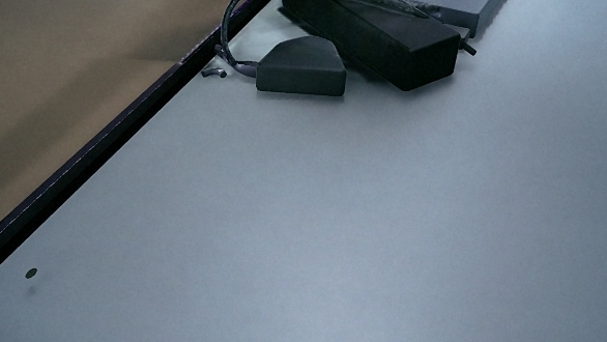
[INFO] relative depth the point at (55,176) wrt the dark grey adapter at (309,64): -10.4 centimeters.
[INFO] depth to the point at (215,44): 72.7 centimeters.
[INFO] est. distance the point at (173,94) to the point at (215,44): 8.5 centimeters.
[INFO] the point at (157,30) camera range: 71.6 centimeters.
